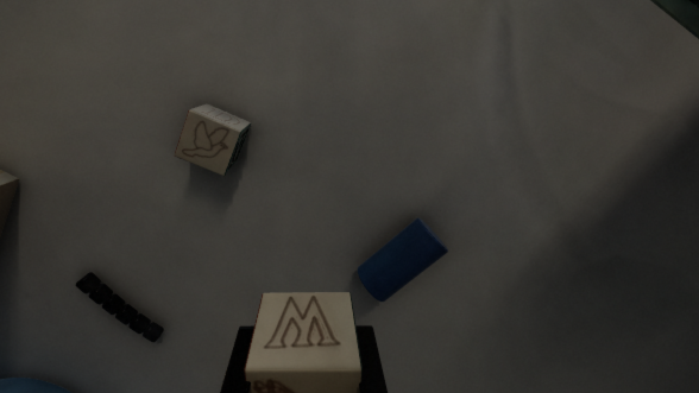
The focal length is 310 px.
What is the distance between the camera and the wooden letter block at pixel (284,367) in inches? It's about 3.2 in away.
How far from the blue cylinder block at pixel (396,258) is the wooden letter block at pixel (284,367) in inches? I get 5.5 in.
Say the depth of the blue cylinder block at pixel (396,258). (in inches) Roughly 8.1 in.
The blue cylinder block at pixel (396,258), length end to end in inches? Approximately 2.3 in.
